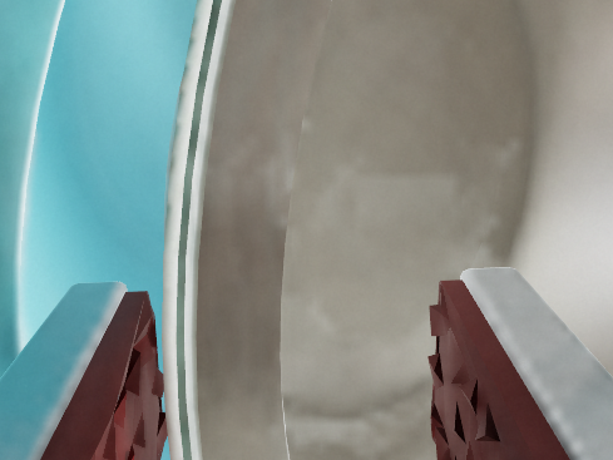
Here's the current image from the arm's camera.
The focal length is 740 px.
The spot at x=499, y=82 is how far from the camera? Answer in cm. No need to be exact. 17 centimetres
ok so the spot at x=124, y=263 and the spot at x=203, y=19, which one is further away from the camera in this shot the spot at x=124, y=263
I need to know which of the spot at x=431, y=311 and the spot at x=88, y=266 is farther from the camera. the spot at x=88, y=266
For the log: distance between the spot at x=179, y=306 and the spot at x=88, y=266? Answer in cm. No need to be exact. 11 centimetres
